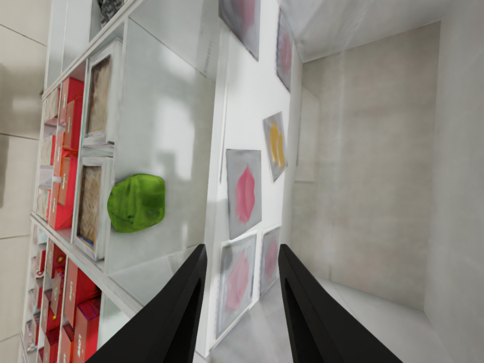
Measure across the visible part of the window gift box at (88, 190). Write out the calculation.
Physical span ~ 22.3 cm
Edge pixels: (83, 250), (92, 156)
Apparent span = sqrt((92 - 83)**2 + (250 - 156)**2) = 94 px
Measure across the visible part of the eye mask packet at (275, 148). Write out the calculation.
Physical span ~ 10.8 cm
Edge pixels: (272, 115), (279, 176)
Apparent span = sqrt((279 - 272)**2 + (176 - 115)**2) = 61 px
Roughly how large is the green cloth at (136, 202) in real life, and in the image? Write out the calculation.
Physical span ~ 11.3 cm
Edge pixels: (136, 173), (136, 231)
Apparent span = 231 - 173 = 58 px
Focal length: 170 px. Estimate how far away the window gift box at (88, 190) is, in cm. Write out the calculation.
Depth = focal length * physical span / apparent span = 170 * 22.3 / 94 = 40.3 cm
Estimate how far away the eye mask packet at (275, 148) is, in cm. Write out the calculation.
Depth = focal length * physical span / apparent span = 170 * 10.8 / 61 = 30.1 cm
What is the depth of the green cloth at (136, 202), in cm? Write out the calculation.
Depth = focal length * physical span / apparent span = 170 * 11.3 / 58 = 33.1 cm
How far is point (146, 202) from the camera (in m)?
0.342
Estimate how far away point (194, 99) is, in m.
0.472
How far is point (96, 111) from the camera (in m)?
0.426
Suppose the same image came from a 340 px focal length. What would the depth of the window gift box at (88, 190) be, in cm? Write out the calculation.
Depth = focal length * physical span / apparent span = 340 * 22.3 / 94 = 80.7 cm
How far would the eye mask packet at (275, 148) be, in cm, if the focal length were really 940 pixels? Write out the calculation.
Depth = focal length * physical span / apparent span = 940 * 10.8 / 61 = 166.4 cm
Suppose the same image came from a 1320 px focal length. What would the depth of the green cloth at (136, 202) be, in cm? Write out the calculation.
Depth = focal length * physical span / apparent span = 1320 * 11.3 / 58 = 257.2 cm
